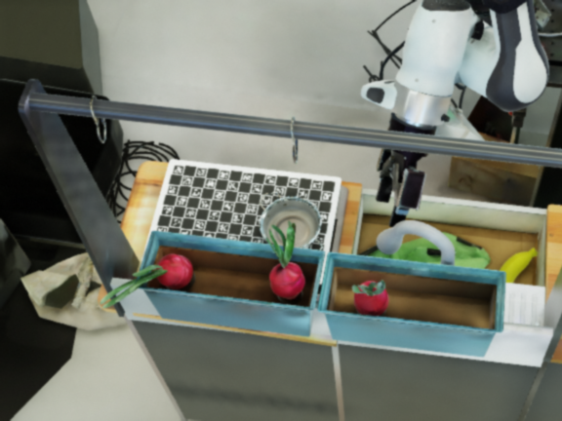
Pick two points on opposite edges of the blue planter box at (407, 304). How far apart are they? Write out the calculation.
Actual span ≈ 26.4 cm
Endpoints: (320, 295), (504, 315)
Span in pixels = √((504 − 320)² + (315 − 295)²) = 185 px
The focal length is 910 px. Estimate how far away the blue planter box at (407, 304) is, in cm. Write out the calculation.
Distance = focal length × actual span / span in pixels = 910 × 26.4 / 185 = 129.9 cm
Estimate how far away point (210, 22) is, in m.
2.550
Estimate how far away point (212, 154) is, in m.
2.318
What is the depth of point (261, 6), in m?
2.583
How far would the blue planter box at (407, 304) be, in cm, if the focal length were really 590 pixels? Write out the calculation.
Distance = focal length × actual span / span in pixels = 590 × 26.4 / 185 = 84.2 cm
